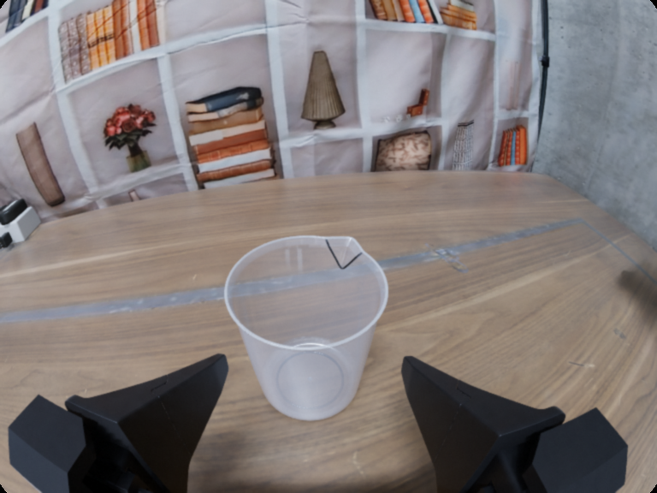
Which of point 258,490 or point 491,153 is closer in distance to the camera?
point 258,490

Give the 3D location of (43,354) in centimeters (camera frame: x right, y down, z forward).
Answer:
(-27.5, 10.4, 15.3)

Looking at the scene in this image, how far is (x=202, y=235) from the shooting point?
0.325 metres

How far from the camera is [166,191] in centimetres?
43.1

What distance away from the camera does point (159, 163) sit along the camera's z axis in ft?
1.293

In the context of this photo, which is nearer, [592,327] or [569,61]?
[592,327]

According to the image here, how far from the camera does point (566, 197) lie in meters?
0.524

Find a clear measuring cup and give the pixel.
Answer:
(324, 326)

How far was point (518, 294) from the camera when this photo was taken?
252 millimetres

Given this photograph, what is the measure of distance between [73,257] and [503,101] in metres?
0.911

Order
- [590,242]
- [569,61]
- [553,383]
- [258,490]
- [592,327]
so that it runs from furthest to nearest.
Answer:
[569,61]
[590,242]
[592,327]
[553,383]
[258,490]

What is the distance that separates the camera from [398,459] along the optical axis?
13.2 cm

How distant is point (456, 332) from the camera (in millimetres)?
215

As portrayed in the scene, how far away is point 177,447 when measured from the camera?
0.073m

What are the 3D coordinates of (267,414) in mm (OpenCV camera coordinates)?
(-40, 110, 157)

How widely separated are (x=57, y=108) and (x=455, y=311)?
24.64 inches

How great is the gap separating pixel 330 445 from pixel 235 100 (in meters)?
0.450

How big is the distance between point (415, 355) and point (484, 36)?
0.666m
